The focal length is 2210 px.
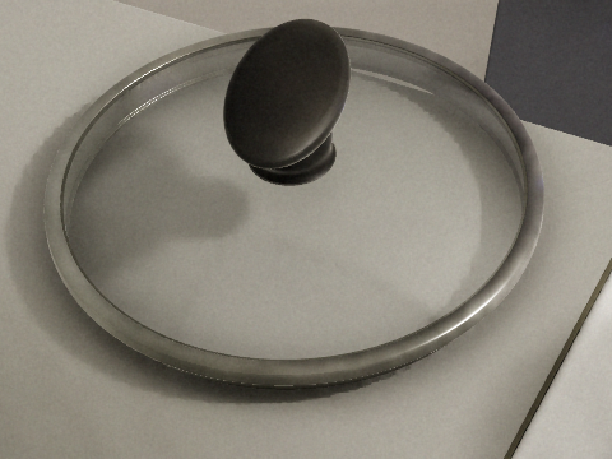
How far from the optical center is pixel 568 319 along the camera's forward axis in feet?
2.17

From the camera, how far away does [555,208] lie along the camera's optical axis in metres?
0.69

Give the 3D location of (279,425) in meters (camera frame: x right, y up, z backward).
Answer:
(-0.008, -0.056, -0.636)

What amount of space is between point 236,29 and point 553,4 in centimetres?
118.0

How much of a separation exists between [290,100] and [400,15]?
154.5 centimetres

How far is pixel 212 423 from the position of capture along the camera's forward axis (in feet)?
2.09

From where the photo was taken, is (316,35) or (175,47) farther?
(175,47)

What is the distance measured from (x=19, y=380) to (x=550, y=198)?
0.18 m

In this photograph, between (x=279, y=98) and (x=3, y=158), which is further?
(x=3, y=158)

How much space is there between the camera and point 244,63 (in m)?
0.66

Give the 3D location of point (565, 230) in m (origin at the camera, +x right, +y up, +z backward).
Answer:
(0.080, 0.000, -0.687)

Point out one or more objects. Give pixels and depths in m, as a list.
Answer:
- glass lid (369, 172): 0.671 m

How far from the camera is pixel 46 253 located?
0.69m

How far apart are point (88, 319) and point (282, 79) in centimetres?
9.3

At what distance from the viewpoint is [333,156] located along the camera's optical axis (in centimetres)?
67.4

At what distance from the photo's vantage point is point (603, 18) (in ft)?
3.31

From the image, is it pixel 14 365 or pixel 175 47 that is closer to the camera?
pixel 14 365

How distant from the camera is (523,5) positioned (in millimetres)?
1016
